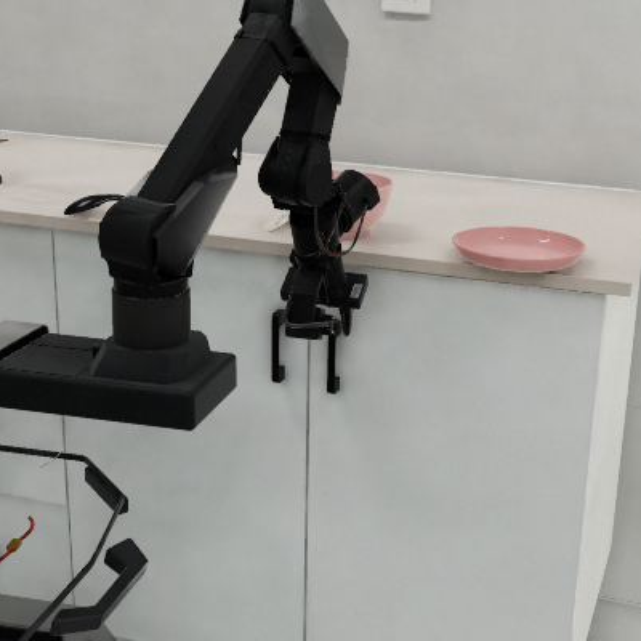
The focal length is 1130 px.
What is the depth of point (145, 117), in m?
2.166
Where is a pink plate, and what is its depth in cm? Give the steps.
Position in the image: (510, 241)
Opposite edges: (455, 249), (586, 249)
Size in pixels = 586 - 455 = 131 px
Physical size ≈ 17.1 cm
Depth = focal length × physical size / size in pixels = 1130 × 17.1 / 131 = 147.5 cm
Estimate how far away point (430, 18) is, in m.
1.953
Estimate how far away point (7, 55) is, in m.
2.214
